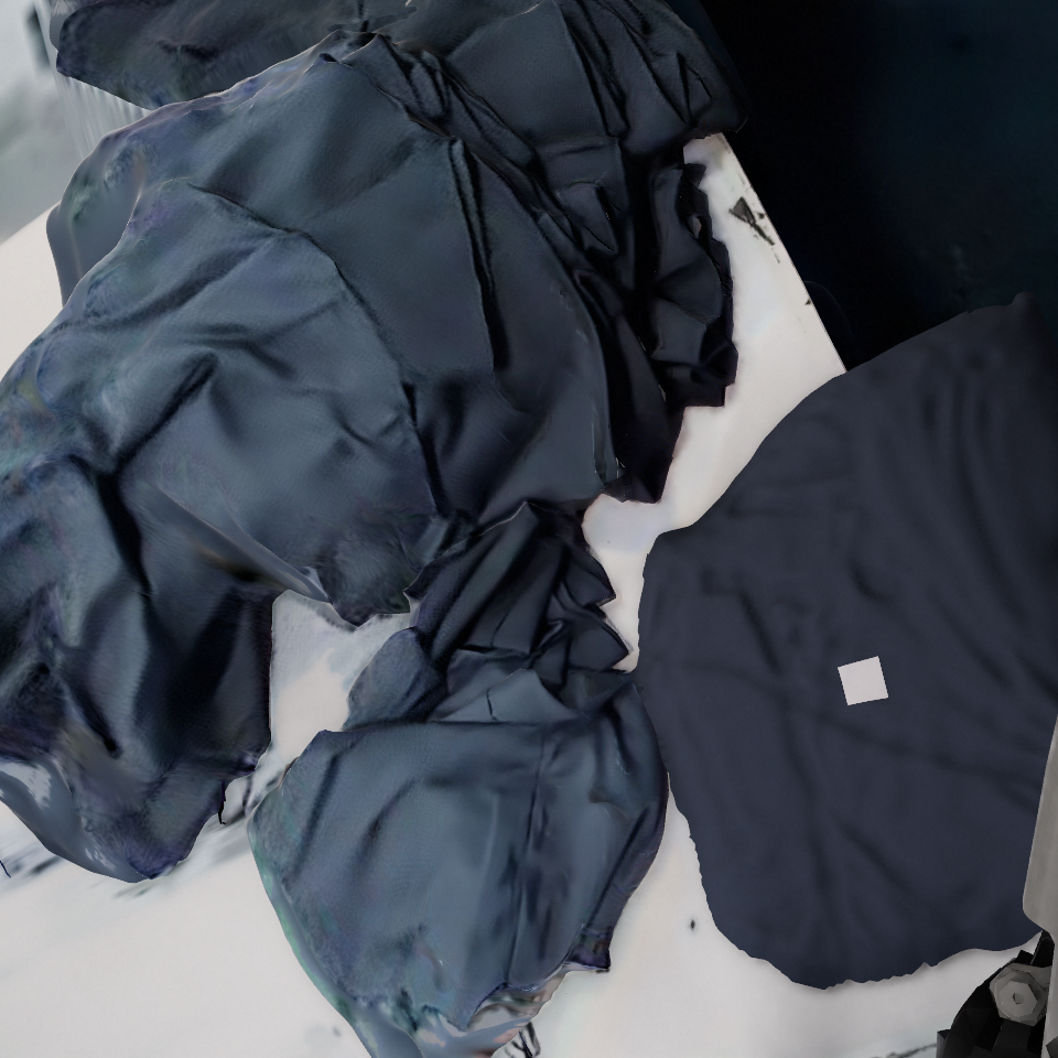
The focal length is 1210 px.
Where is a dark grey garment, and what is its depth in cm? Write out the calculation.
Position in the image: (898, 499)
Endpoints: (806, 396), (996, 951)
Apparent span = √((996 − 806)² + (951 − 396)²) = 587 px
True span ≈ 42.4 cm
Distance = focal length × true span / apparent span = 1210 × 42.4 / 587 = 87.4 cm
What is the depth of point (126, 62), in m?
1.43
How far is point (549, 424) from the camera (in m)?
1.00
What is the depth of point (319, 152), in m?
1.03
